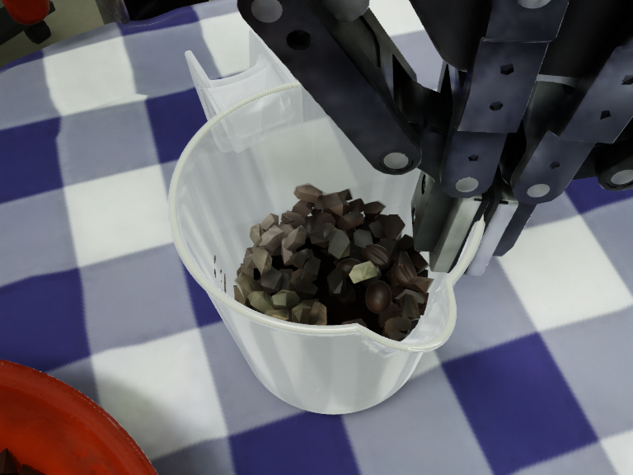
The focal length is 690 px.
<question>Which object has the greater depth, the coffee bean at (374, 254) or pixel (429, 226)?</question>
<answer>The coffee bean at (374, 254).</answer>
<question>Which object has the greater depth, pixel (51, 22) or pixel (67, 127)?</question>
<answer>Pixel (51, 22).</answer>
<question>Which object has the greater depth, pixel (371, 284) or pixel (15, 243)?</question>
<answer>Pixel (15, 243).</answer>
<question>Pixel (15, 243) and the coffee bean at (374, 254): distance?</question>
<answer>15.5 cm.</answer>
